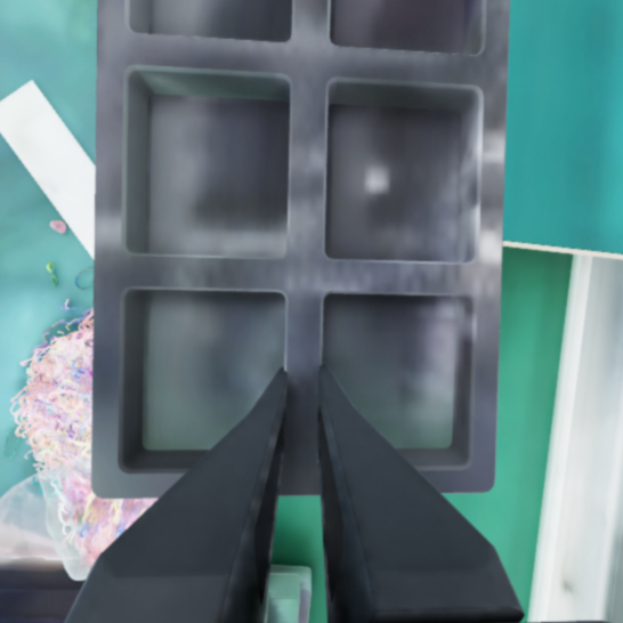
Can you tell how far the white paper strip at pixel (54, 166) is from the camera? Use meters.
0.31
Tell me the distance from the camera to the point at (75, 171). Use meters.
0.31
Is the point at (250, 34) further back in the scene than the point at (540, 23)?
No.
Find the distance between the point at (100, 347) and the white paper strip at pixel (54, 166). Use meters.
0.33
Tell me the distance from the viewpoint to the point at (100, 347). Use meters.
0.11
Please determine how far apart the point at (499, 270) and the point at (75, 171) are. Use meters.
0.40
